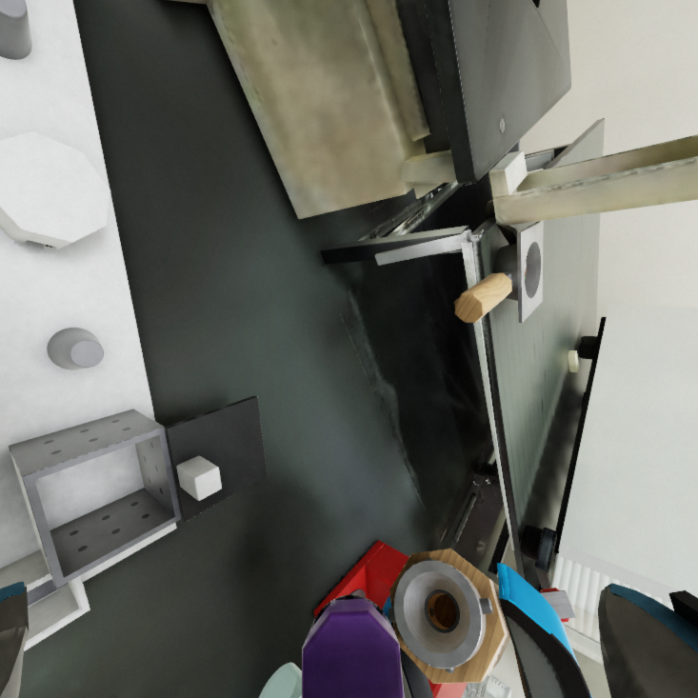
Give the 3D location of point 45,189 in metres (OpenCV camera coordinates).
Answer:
(-0.131, -0.069, 0.146)

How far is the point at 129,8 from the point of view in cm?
20.2

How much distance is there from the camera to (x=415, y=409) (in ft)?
1.720

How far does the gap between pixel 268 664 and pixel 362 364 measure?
0.322 m

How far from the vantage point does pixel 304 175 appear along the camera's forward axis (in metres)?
0.276

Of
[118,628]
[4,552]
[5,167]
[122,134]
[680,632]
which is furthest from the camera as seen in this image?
[118,628]

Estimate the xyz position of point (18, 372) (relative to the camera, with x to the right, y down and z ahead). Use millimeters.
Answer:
(-168, 12, 170)

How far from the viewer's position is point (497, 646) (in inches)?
5.06

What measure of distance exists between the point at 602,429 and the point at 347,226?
15.49 inches

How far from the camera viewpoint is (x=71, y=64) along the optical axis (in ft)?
0.579

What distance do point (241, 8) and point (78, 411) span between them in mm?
269

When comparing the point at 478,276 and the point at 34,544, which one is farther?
the point at 478,276

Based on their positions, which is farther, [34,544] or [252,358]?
[252,358]

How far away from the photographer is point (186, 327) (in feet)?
0.795

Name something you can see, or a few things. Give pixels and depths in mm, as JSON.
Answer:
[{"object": "grinder", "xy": [433, 620], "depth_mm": 144}, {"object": "filter holder", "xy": [486, 296], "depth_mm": 204}, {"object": "purple octagonal prism", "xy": [340, 680], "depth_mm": 72}]

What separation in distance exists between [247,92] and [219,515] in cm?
33.1

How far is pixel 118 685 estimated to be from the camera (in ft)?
0.748

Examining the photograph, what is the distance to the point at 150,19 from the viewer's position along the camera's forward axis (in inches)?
8.33
